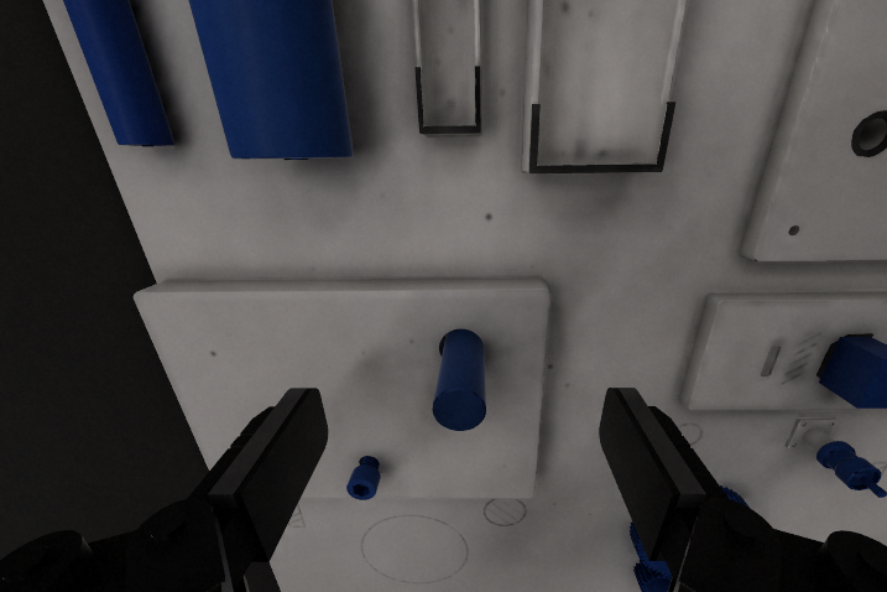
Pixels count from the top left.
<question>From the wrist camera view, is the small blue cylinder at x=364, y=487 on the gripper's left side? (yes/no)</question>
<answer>yes</answer>
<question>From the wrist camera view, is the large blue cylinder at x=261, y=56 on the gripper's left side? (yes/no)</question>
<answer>yes</answer>
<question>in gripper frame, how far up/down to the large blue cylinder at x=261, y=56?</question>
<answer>up by 92 mm</answer>
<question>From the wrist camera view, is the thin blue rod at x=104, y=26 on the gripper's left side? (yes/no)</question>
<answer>yes</answer>
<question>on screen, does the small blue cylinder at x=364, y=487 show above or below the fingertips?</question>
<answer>below</answer>
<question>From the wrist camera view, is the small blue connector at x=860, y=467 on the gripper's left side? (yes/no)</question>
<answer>no</answer>
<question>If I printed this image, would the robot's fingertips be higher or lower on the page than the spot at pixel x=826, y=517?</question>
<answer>higher</answer>
